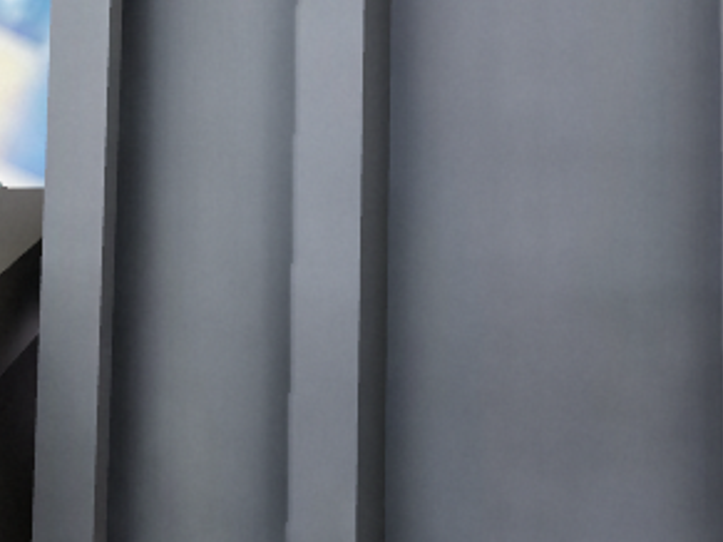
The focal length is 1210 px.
(1) Tell me how far into the scene the spot at pixel x=520, y=244 sits, measured from the camera.
A: 6.9 centimetres
B: 4.1 centimetres
C: 2.5 centimetres
D: 1.5 centimetres
Solution: A
(2) For this image, determine the depth of the spot at pixel x=244, y=411.
A: 10.2 centimetres
B: 7.3 centimetres
Solution: B
(3) Where along the depth axis is the spot at pixel x=192, y=316, counting from the camera?
A: 12.5 centimetres
B: 7.5 centimetres
Solution: B
(4) Please report the distance between the lens and the spot at pixel x=80, y=220.
A: 11.1 centimetres
B: 4.7 centimetres
C: 7.2 centimetres
D: 3.1 centimetres
Solution: C
(5) Distance of the spot at pixel x=165, y=142 from camera < 3.6 centimetres?
A: No
B: Yes
Solution: A
